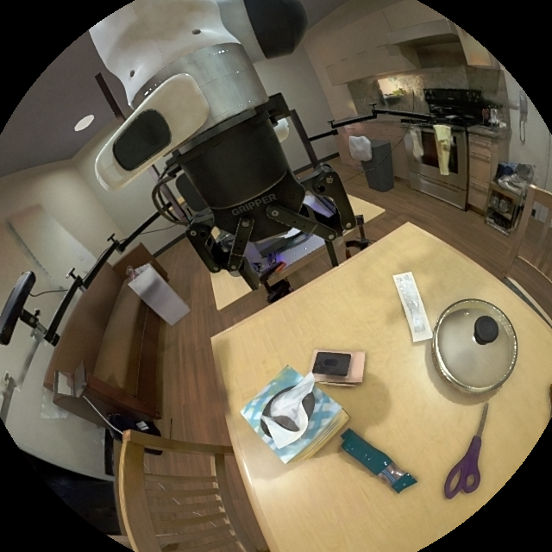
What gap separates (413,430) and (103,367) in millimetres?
2031

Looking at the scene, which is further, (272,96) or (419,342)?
(419,342)

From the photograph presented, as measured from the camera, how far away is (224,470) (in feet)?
1.60

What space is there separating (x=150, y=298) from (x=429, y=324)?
2.10 metres

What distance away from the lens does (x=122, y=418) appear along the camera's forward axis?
101.3 cm

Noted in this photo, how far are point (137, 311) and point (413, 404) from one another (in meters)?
2.10

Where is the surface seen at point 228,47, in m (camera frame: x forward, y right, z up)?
(0.068, -0.027, 0.130)

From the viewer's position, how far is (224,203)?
0.14 m

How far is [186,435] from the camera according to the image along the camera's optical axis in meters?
1.10

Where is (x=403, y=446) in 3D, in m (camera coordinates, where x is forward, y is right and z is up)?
(0.235, 0.217, -0.291)

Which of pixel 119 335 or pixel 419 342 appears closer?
pixel 419 342

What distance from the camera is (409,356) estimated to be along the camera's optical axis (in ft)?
1.14

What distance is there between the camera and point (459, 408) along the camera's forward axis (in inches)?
8.93

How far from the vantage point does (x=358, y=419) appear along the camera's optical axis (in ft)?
1.01

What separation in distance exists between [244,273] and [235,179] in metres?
0.12

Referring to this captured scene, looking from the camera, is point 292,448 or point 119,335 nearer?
point 292,448

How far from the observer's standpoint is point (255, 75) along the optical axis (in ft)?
0.30

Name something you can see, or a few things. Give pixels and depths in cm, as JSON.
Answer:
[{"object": "chair", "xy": [135, 461], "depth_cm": 29.7}, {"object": "teal snack bar pack", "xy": [354, 443], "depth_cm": 26.2}, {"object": "glass pot lid", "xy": [473, 364], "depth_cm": 23.4}, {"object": "white tissue", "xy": [284, 405], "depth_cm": 24.5}, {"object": "long white package", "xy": [417, 311], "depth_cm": 38.5}]
